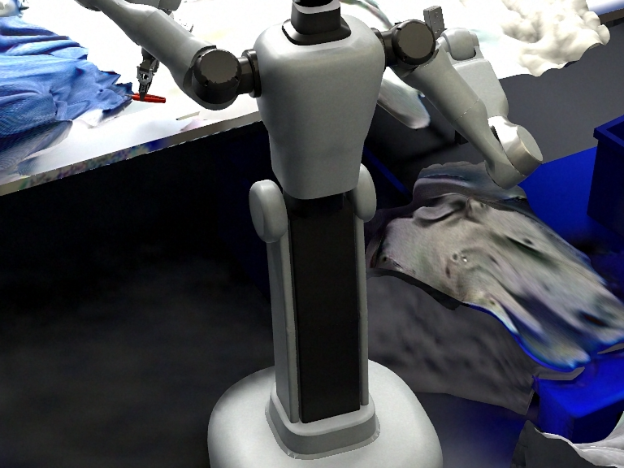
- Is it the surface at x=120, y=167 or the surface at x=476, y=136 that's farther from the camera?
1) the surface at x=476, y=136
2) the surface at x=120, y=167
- 2)
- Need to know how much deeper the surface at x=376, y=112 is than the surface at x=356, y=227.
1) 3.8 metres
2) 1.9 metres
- 2)
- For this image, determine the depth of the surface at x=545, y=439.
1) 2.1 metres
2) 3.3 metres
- 2)
